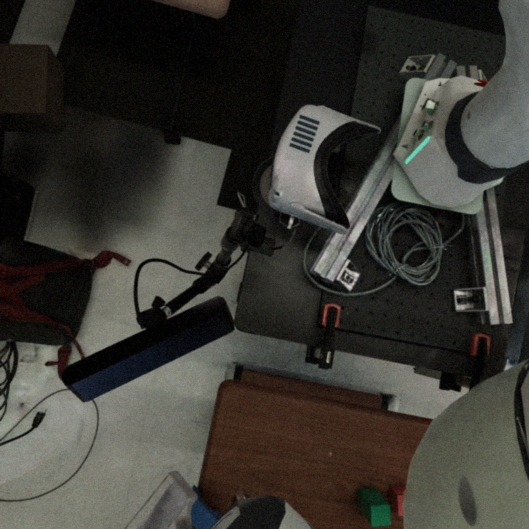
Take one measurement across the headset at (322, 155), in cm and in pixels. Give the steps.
Physical size ≈ 16.6 cm
Endpoints: (302, 219), (337, 111)
Size in the image = √((337 - 302)² + (219 - 111)²) = 114 px
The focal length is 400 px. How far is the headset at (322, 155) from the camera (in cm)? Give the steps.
Distance from the camera = focal length × physical size / size in the image = 400 × 16.6 / 114 = 58.2 cm
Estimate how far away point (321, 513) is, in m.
0.617
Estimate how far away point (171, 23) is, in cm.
137.1
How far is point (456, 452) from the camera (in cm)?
12.4
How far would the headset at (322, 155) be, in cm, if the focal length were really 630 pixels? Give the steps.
Distance from the camera = focal length × physical size / size in the image = 630 × 16.6 / 114 = 91.7 cm
